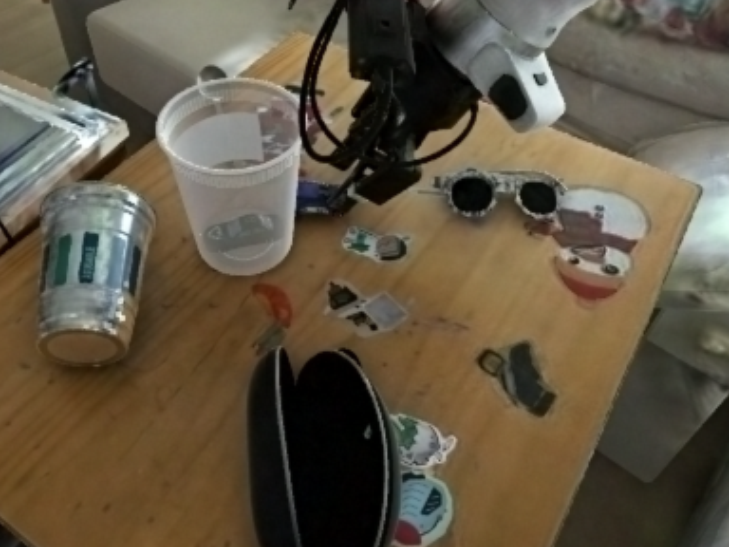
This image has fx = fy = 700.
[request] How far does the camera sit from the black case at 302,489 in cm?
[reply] Roughly 49.0 cm.
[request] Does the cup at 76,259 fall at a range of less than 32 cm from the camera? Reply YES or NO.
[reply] NO
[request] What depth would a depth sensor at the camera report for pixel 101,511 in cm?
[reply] Somewhere near 47.6 cm.
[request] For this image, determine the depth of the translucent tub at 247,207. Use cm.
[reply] 53.3 cm.
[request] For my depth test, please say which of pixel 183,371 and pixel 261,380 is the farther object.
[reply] That's pixel 183,371.
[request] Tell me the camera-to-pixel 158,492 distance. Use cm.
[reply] Its depth is about 48.6 cm.
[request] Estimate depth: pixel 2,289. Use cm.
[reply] Maybe 58.6 cm.
